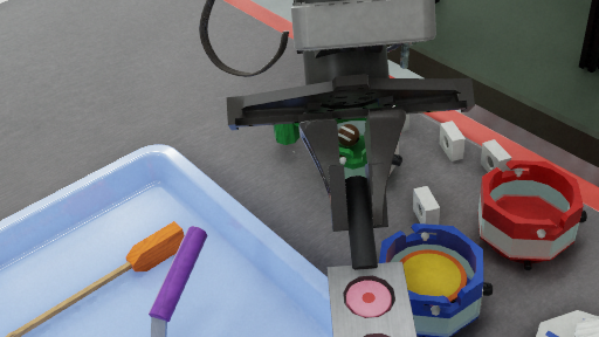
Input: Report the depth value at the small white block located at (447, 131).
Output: 67.1 centimeters
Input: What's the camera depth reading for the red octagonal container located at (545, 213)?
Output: 59.2 centimeters
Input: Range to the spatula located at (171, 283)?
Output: 49.7 centimeters
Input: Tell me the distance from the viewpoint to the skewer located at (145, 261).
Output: 59.0 centimeters
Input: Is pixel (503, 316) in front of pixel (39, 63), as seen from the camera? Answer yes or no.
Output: yes
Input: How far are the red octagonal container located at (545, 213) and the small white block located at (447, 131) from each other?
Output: 12.8 centimeters
